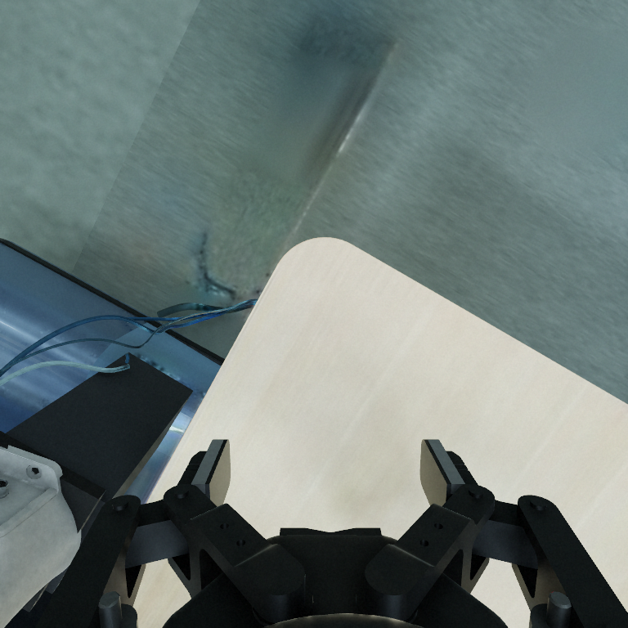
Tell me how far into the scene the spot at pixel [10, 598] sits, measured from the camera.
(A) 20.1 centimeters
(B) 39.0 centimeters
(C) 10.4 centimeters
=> B
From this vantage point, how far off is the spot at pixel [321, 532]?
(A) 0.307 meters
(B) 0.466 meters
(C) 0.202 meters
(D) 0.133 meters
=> D
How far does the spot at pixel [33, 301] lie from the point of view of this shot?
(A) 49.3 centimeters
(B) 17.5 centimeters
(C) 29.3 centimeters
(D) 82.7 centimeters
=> D
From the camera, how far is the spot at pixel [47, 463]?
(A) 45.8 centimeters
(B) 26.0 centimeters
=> A
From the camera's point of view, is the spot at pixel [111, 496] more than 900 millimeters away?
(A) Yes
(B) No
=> B
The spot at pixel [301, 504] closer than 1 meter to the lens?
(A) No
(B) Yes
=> B
